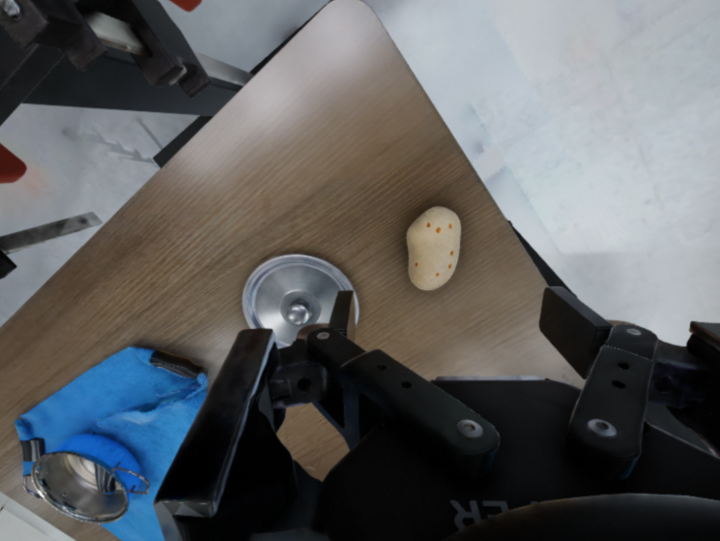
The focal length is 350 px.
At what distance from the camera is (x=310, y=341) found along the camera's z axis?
0.361 feet

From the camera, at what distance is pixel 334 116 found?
23.9cm

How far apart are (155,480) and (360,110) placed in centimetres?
42.6

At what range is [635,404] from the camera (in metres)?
0.074

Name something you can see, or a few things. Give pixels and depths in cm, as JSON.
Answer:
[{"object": "blue pot", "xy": [62, 467], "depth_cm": 36.8}, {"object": "potato", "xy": [440, 225], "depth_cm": 23.5}]

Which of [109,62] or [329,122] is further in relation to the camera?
[109,62]

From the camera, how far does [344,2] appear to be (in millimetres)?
215

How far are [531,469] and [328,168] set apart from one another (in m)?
0.224

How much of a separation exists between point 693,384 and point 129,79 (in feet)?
1.676

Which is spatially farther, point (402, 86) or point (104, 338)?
point (104, 338)

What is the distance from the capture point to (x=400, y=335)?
0.992 ft

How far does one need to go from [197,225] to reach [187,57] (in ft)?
0.378

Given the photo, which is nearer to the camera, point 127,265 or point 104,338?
point 127,265

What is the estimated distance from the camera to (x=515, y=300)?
28.5 cm

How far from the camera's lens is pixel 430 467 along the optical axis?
69 millimetres

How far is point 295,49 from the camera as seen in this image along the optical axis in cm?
22.5

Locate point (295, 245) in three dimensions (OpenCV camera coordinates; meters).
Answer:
(-0.051, -0.020, 0.276)

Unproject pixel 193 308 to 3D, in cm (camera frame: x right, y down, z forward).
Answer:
(-14.5, 3.3, 30.2)
